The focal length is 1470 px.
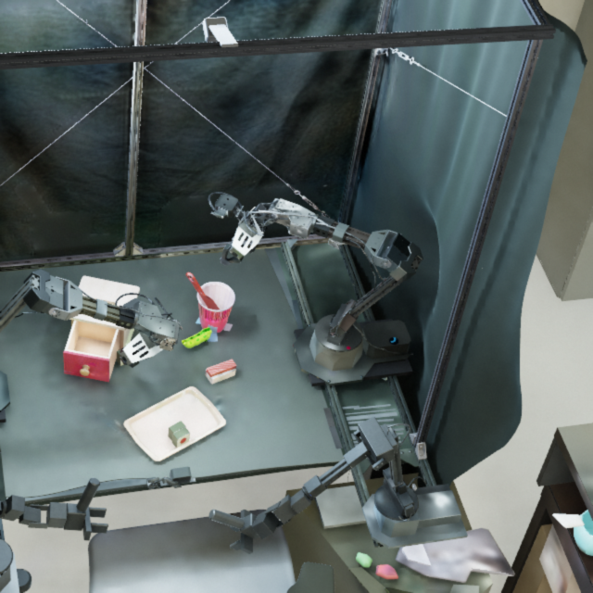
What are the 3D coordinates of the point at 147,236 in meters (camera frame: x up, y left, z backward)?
(0.161, 0.399, -3.950)

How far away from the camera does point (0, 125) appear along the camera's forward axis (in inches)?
139.67

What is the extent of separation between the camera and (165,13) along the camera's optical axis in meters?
3.422

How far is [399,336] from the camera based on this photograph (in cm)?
378.5

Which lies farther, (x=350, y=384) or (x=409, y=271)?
(x=350, y=384)

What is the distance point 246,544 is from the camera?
3261 mm

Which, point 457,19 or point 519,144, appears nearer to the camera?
point 519,144

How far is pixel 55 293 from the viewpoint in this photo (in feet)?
10.916

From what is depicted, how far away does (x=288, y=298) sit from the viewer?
12.921 feet

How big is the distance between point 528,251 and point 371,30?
0.892m

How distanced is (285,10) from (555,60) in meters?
0.915

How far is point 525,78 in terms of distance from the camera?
2.787 meters

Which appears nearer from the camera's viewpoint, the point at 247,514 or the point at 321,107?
the point at 247,514

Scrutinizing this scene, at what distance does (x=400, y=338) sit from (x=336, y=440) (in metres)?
0.336

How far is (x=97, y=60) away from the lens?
8.198 ft

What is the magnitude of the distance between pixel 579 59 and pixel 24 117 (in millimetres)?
1454

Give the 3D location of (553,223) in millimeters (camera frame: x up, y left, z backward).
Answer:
(251, -887, -5070)
